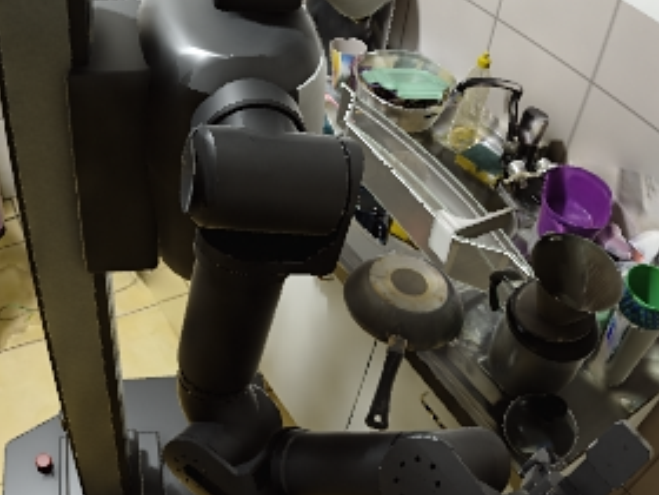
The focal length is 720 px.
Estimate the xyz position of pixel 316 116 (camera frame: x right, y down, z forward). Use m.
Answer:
(-0.012, -0.128, 0.702)

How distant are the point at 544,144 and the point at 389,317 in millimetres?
602

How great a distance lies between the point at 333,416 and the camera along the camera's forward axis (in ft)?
5.231

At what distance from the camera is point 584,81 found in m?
1.330

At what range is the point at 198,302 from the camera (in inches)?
25.35

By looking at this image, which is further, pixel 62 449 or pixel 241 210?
pixel 62 449

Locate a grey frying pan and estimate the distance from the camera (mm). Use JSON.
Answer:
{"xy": [403, 293], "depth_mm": 1146}

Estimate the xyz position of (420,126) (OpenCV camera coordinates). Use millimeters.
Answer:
(200, -261, 1549)

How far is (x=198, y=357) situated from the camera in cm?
67.2

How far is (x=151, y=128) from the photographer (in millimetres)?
688

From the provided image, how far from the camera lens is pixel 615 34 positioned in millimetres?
1231

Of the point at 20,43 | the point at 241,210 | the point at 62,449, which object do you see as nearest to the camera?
the point at 241,210

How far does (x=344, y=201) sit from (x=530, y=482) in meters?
0.347

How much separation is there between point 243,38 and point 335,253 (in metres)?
0.218

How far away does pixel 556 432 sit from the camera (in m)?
0.994

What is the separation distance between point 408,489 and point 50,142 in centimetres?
48.5

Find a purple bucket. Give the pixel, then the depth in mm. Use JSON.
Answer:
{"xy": [570, 185], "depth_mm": 1374}

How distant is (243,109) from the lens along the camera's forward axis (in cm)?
60.5

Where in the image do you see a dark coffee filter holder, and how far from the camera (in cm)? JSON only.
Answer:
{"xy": [570, 295], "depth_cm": 104.8}
